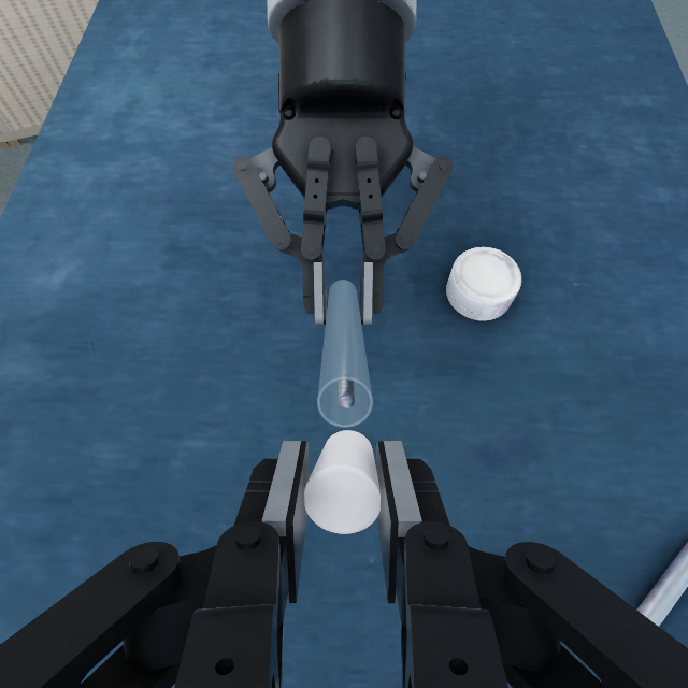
What's the camera's distance to the surface at (346, 130) (inches)?
I'd estimate 11.2 in.

Find which of the clear tube near (345, 366) and the white plug near (332, 485) lies farther from the camera.
The clear tube is more distant.

Depth of the surface at (498, 228) from the viewer (inches)?
Close to 18.8 in.

What depth would a depth sensor at the camera report for the white round lid near (471, 290) (inches)?
I'd estimate 16.0 in.

If I'm looking through this camera, how far away is the surface at (187, 298) (inches)?
Maybe 17.4 in.

Checking: how far is the surface at (187, 298) from the white round lid near (471, 290) (inches)?
9.9 in

